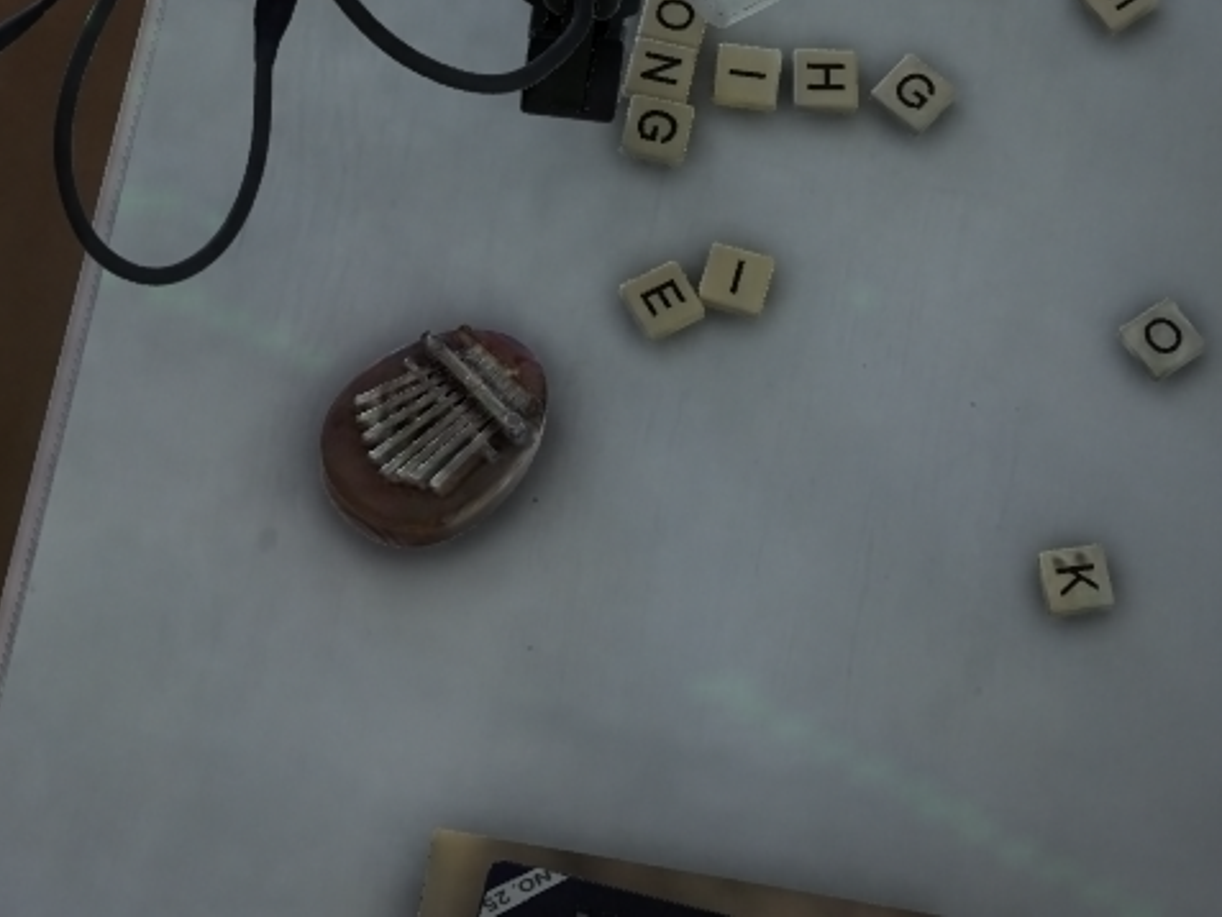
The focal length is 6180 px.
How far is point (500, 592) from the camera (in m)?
1.789
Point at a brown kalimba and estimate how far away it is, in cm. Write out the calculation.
Pixel: (423, 439)
Edge pixels: (346, 521), (523, 343)
Size in pixels = sqrt((523 - 346)^2 + (521 - 343)^2) = 251 px
Physical size ≈ 7.4 cm
Distance = focal length * physical size / size in pixels = 6180 * 7.4 / 251 = 182.2 cm
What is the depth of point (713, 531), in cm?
179.9
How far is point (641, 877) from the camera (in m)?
1.723
